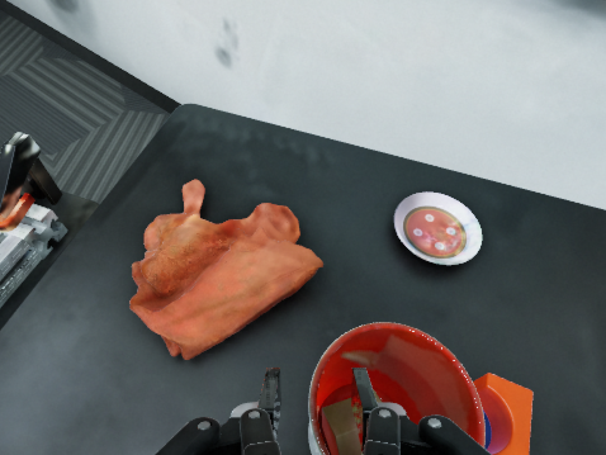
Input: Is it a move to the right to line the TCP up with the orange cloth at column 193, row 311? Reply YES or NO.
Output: NO
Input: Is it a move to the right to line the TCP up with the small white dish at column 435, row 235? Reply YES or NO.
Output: YES
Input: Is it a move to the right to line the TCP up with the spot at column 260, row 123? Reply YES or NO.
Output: NO
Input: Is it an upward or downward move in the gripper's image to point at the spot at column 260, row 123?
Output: up
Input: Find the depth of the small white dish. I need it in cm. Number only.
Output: 39.3
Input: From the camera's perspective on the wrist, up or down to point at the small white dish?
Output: up
